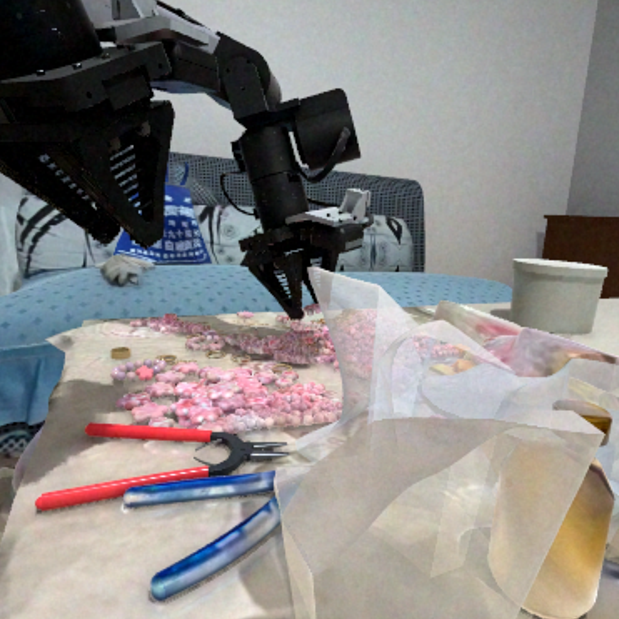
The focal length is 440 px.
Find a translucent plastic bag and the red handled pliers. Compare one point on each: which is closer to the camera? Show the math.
Translucent plastic bag: pixel (422, 493), depth ≈ 15.0 cm
Red handled pliers: pixel (112, 491), depth ≈ 25.8 cm
Comparison: 15.0 < 25.8
Closer to the camera: translucent plastic bag
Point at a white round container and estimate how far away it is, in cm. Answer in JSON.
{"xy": [544, 294], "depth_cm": 76.0}
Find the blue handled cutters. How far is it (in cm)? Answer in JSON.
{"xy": [246, 539], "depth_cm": 22.5}
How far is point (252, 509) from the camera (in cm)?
26.0
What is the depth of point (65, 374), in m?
0.444
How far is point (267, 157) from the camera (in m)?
0.462
